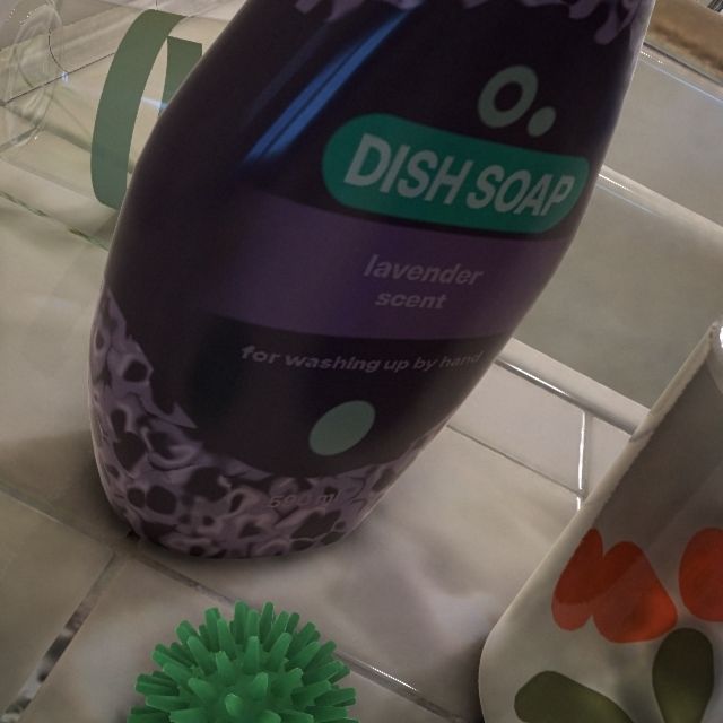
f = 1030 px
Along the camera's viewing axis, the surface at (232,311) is 7.7 inches out.
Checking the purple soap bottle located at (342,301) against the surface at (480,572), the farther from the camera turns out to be the surface at (480,572).
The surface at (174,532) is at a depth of 9.1 inches.
